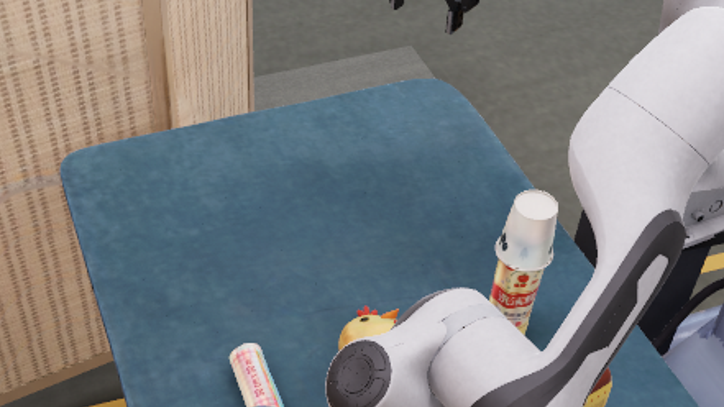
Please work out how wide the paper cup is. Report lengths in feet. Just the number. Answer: 0.2
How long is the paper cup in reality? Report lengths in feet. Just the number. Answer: 0.3
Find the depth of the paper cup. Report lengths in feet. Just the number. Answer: 4.4
